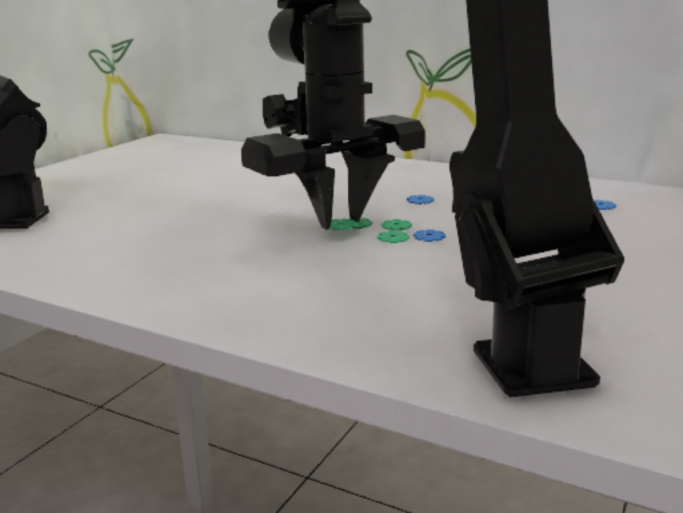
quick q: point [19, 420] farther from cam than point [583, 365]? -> Yes
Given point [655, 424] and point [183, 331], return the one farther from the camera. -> Point [183, 331]
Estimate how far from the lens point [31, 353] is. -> Approx. 209.6 centimeters
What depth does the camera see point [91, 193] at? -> Approx. 94.3 centimeters
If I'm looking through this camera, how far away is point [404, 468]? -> Approx. 158.5 centimeters
